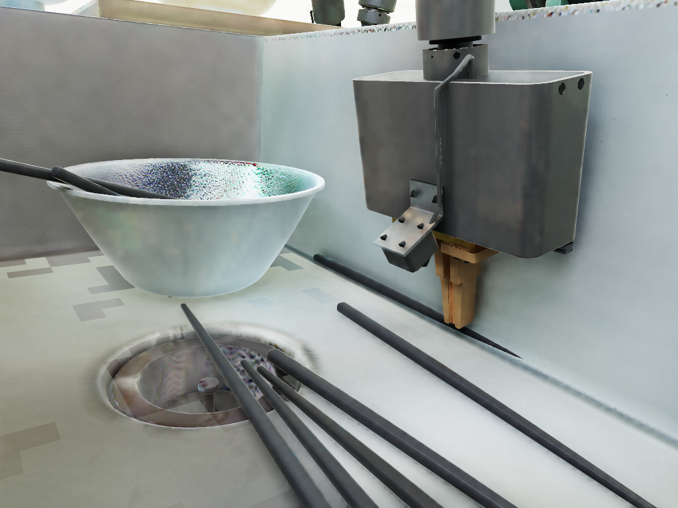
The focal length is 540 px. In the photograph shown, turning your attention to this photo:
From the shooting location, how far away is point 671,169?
0.257 metres

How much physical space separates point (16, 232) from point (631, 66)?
48.1cm

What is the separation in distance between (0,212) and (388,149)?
13.68 inches

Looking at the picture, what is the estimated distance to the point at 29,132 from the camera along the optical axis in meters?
0.463

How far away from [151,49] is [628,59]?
40.7cm

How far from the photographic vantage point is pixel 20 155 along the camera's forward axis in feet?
1.518

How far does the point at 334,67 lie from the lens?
1.541ft

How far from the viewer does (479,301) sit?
1.183ft

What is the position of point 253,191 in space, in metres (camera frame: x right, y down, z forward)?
(-0.080, -0.059, 0.511)

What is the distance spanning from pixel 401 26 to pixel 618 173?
0.655ft

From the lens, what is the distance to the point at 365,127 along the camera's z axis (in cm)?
34.7

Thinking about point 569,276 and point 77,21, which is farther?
point 77,21

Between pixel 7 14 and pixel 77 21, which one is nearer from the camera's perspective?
pixel 7 14

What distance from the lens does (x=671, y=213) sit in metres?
0.259

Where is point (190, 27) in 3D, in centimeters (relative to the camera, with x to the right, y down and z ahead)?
(-14.6, -22.3, 53.1)

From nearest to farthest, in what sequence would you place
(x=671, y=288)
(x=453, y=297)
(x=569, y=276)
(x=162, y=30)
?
(x=671, y=288) → (x=569, y=276) → (x=453, y=297) → (x=162, y=30)

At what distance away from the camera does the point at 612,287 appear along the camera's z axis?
0.286 m
